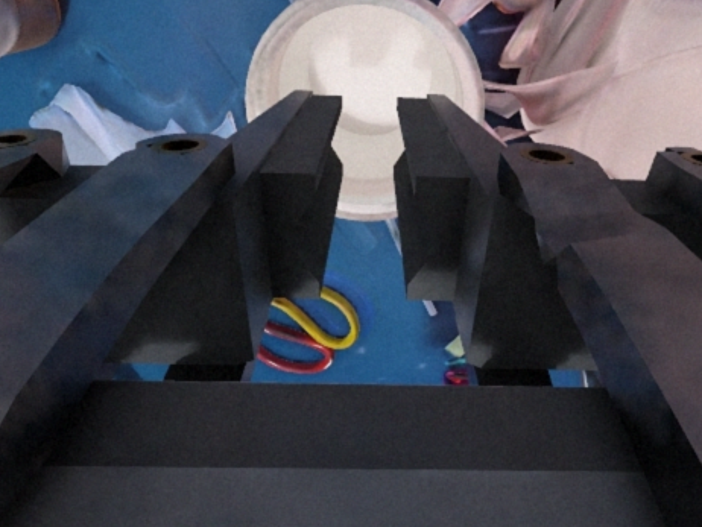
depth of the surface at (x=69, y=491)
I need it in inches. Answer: About 0.8 inches from the camera.
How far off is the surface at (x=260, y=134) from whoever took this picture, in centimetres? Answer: Roughly 7.0 centimetres from the viewpoint.
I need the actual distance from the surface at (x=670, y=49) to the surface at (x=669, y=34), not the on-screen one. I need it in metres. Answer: Close to 0.006 metres.
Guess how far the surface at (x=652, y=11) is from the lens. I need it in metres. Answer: Maybe 0.155 metres.
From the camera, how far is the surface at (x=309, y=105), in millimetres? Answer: It's about 93 millimetres away.
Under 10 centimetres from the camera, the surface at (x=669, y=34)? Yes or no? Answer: No.
